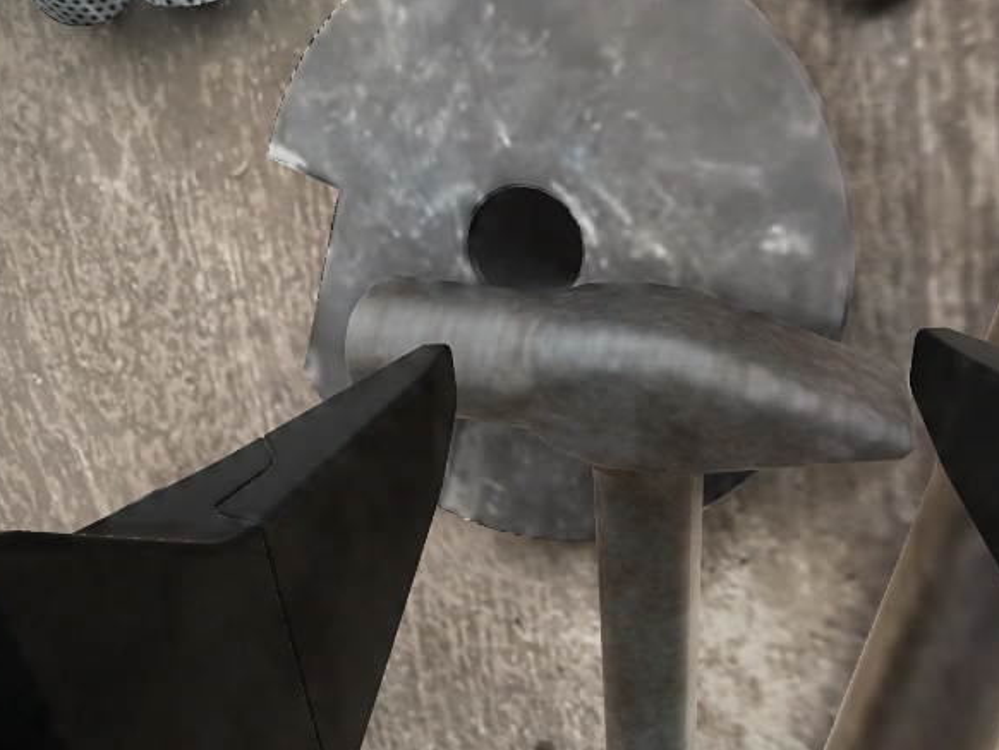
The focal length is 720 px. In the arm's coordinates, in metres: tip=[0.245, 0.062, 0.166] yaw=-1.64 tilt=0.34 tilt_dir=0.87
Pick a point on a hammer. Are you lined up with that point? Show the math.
Hammer: pixel (641, 344)
Going straight down, the gripper lands at: (740, 267)
Offset right in the picture ≈ -0.016 m
Offset up in the picture ≈ -0.009 m
Picture right, in the arm's axes = (cos(yaw), sin(yaw)) = (cos(-1.64), sin(-1.64)) = (-0.069, -0.998)
Picture up, in the arm's axes = (-sin(yaw), cos(yaw)) = (0.998, -0.069)
Move = offset right · picture right + offset up · picture up = -0.016 · (-0.069, -0.998) + (-0.009) · (0.998, -0.069) = (-0.008, 0.017) m
New position = tip + move = (0.245, 0.062) + (-0.008, 0.017) = (0.237, 0.079) m
Distance to move = √((-0.008)² + 0.017²) = 0.019 m
Lined up (within 0.02 m)? 0.019 < 0.02, so yes
